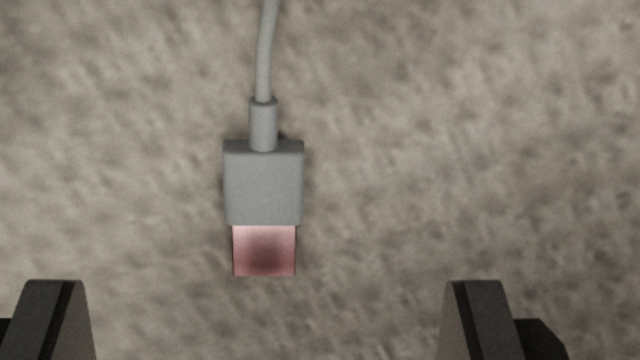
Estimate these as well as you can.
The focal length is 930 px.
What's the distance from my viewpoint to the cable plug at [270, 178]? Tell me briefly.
16.3 cm or so.
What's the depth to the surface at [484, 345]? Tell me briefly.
11.4 cm.
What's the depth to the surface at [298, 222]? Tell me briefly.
Close to 16.8 cm.
